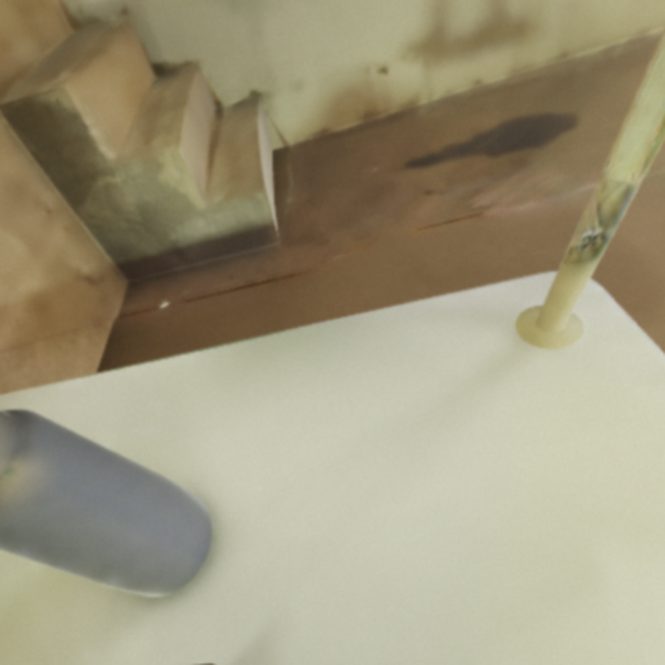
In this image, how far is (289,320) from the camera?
4.837 ft

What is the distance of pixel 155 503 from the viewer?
0.144 meters

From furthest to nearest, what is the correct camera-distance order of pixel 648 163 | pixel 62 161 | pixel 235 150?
pixel 235 150 > pixel 62 161 > pixel 648 163

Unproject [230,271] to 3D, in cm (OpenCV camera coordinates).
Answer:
(-53.0, -25.9, 177.6)

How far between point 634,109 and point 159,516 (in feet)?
0.876

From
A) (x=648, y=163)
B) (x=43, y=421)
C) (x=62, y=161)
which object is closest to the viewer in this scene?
(x=43, y=421)

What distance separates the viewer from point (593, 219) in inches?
8.20

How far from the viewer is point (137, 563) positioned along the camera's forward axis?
0.134 metres

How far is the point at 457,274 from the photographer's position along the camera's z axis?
5.001ft

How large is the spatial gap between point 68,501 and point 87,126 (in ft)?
5.740

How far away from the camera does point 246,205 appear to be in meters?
1.728

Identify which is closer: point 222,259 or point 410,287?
point 410,287

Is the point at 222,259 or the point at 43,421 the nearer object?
the point at 43,421

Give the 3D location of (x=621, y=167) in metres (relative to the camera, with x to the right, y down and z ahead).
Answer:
(0.124, -0.067, 0.190)

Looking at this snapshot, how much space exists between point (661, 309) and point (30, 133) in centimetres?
226.2

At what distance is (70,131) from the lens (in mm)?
1405

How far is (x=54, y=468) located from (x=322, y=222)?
1.929 meters

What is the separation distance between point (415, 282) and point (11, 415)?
1489 millimetres

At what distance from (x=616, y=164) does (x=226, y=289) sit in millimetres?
1633

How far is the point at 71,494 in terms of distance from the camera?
106 mm

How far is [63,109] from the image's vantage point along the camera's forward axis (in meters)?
1.362

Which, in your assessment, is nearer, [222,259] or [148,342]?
[148,342]

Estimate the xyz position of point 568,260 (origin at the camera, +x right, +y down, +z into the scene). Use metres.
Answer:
(0.128, -0.034, 0.228)
